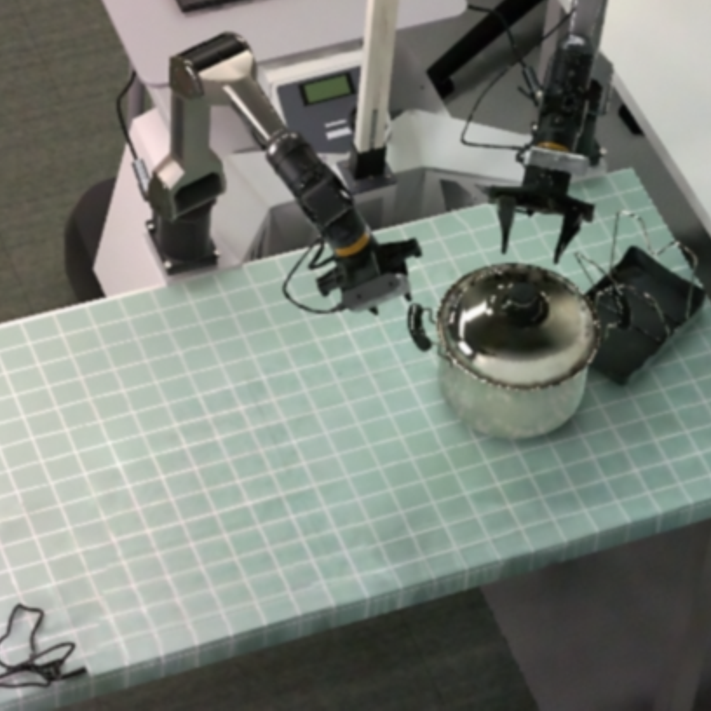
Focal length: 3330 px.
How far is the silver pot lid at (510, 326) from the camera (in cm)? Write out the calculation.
True size ~ 21.3 cm
Opposite edges: (439, 326), (595, 326)
Apparent size = 595 - 439 = 156 px
Distance = focal length * true size / apparent size = 3330 * 21.3 / 156 = 454.7 cm
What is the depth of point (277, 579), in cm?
438.7
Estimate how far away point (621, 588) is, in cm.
535.4
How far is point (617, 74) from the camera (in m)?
5.06
